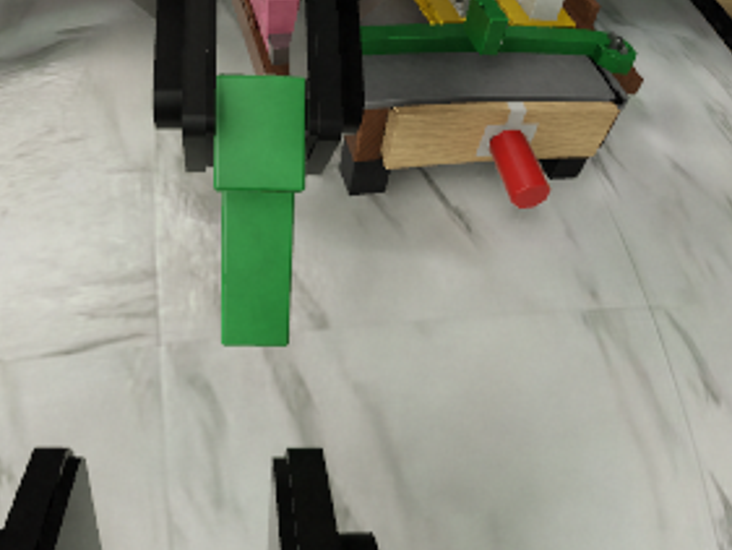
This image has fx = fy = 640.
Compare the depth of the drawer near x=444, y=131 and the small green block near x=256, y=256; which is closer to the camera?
The small green block.

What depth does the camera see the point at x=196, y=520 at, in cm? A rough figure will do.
28 cm.

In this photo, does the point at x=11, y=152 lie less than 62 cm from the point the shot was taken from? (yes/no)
Yes.

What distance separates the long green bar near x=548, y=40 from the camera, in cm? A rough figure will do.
37 cm.

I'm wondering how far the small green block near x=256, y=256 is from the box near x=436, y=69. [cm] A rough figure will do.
25 cm.

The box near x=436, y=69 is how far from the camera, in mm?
354 mm.

